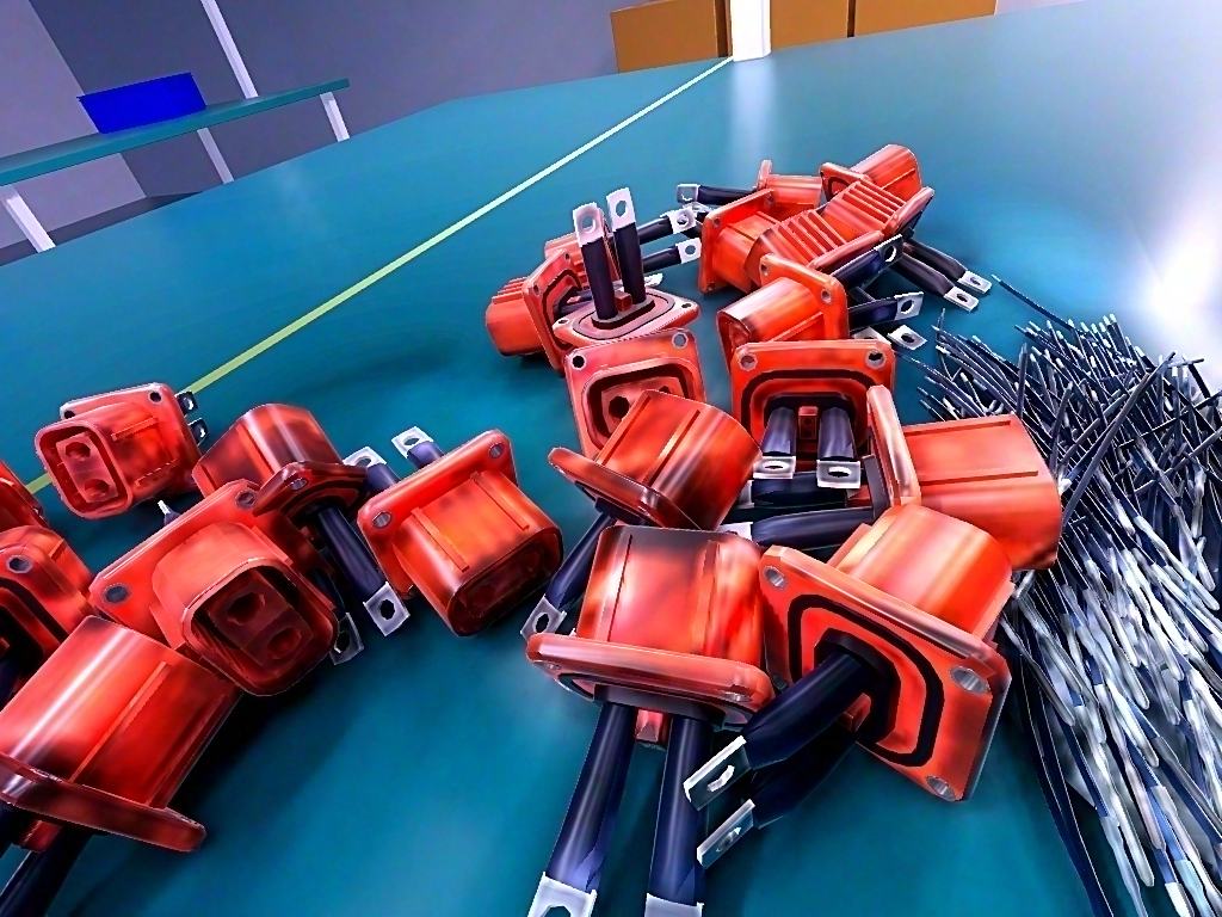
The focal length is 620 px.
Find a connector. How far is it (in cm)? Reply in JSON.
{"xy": [925, 588], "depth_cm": 9.5}
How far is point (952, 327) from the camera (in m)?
0.223
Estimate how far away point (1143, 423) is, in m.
0.159
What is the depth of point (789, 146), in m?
0.467
